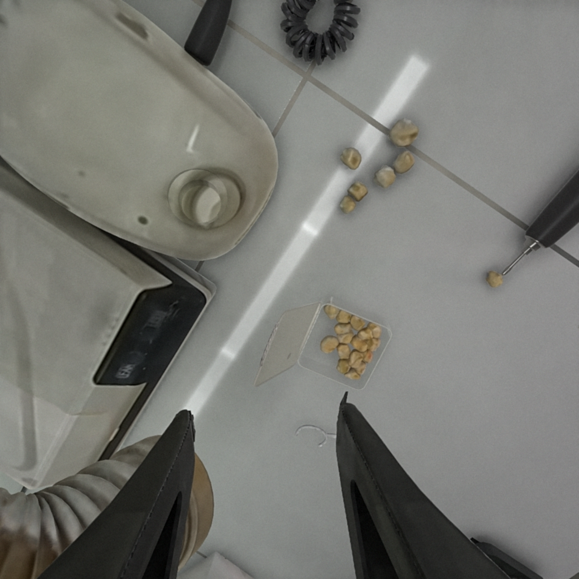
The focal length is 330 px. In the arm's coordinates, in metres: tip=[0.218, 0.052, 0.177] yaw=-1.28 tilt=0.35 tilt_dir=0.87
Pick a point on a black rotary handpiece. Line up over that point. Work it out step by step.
Black rotary handpiece: at (564, 214)
Where the gripper would land: (302, 309)
Gap right in the image ~ 0.148 m
Gap up in the image ~ 0.062 m
Image right, in the arm's axes = (cos(yaw), sin(yaw)) = (cos(-1.28), sin(-1.28)) = (0.287, -0.958)
Image up, in the arm's axes = (-sin(yaw), cos(yaw)) = (0.958, 0.287)
Move = gap right * image right + gap up * image up = 0.148 * (0.287, -0.958) + 0.062 * (0.958, 0.287) = (0.102, -0.124) m
New position = tip + move = (0.218, 0.052) + (0.102, -0.124) = (0.320, -0.072) m
Distance to move = sqrt(0.102**2 + (-0.124)**2) = 0.161 m
Lined up before moving (within 0.02 m)? 0.161 >= 0.02, so no
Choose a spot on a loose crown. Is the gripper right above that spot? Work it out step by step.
Loose crown: at (349, 159)
Where the gripper would land: (302, 309)
Gap right in the image ~ 0.023 m
Gap up in the image ~ 0.090 m
Image right, in the arm's axes = (cos(yaw), sin(yaw)) = (cos(-1.28), sin(-1.28)) = (0.287, -0.958)
Image up, in the arm's axes = (-sin(yaw), cos(yaw)) = (0.958, 0.287)
Move = gap right * image right + gap up * image up = 0.023 * (0.287, -0.958) + 0.090 * (0.958, 0.287) = (0.093, 0.004) m
New position = tip + move = (0.218, 0.052) + (0.093, 0.004) = (0.311, 0.056) m
Distance to move = sqrt(0.093**2 + 0.004**2) = 0.093 m
Lined up (within 0.02 m)? 0.093 >= 0.02, so no
